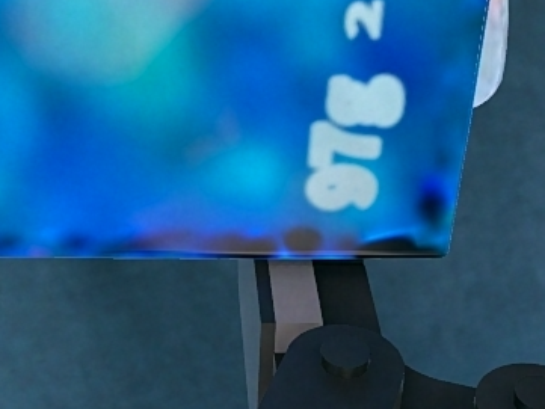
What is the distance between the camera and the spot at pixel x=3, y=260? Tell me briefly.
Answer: Estimated at 30.4 cm.
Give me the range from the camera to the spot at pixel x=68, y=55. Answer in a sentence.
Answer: It's roughly 12.1 cm from the lens.
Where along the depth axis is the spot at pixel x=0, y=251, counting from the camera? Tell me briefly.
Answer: Estimated at 13.2 cm.
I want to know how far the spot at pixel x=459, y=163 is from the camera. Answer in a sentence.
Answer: That's 13.0 cm.
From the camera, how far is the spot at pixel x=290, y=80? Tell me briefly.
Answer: Close to 12.4 cm.
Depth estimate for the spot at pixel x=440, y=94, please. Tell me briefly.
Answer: Depth: 12.6 cm.
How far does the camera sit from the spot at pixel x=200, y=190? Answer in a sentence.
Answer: It's roughly 13.0 cm from the lens.
